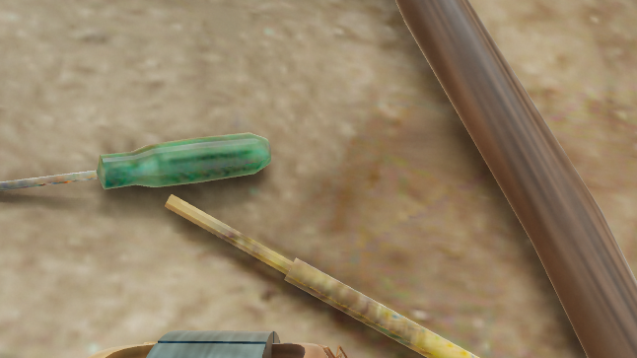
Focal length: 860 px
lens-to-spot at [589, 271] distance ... 16 inches
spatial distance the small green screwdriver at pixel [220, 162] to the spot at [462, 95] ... 5 inches
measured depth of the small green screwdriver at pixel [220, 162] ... 16 inches
